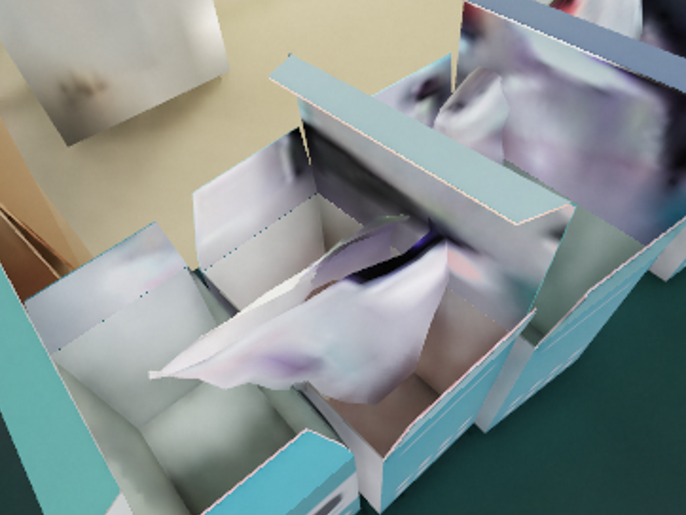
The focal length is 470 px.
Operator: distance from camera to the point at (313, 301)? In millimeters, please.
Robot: 191 millimeters
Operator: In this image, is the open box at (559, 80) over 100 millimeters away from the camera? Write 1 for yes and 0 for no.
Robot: 1
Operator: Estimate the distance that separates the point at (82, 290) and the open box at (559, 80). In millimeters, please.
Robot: 243 millimeters
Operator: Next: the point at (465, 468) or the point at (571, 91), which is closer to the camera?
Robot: the point at (571, 91)
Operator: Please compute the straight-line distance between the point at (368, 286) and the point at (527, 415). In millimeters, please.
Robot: 178 millimeters
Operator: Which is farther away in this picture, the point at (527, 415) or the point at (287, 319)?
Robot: the point at (527, 415)
